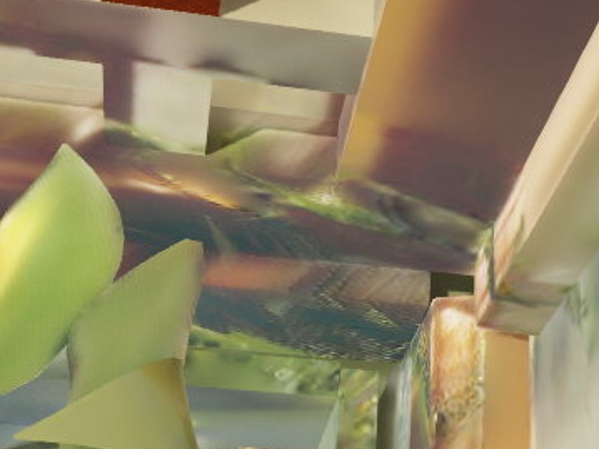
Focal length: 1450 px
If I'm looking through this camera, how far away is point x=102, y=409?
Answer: Depth: 41.5 centimetres.
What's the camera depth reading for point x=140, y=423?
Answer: It's 42.3 centimetres away.
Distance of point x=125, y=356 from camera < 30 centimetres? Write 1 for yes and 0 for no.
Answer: 0
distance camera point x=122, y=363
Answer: Roughly 49.5 centimetres from the viewpoint.
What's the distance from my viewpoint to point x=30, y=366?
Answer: Maybe 50.2 centimetres.
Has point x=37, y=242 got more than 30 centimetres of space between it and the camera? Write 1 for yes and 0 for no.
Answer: 1
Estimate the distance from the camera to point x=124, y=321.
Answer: About 50.2 centimetres from the camera.
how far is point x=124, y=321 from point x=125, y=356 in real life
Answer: Around 1.3 centimetres.
